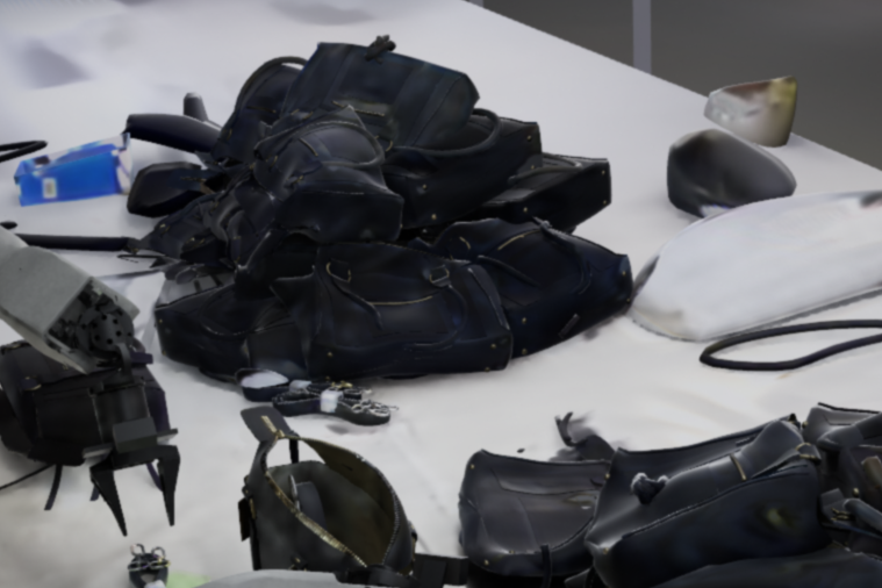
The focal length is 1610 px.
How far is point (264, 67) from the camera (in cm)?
282.9
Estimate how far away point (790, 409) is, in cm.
211.8
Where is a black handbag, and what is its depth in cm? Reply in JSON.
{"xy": [346, 337], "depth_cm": 226.5}
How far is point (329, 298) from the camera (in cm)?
231.0
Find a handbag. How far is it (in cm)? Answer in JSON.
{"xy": [765, 492], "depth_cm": 136.4}
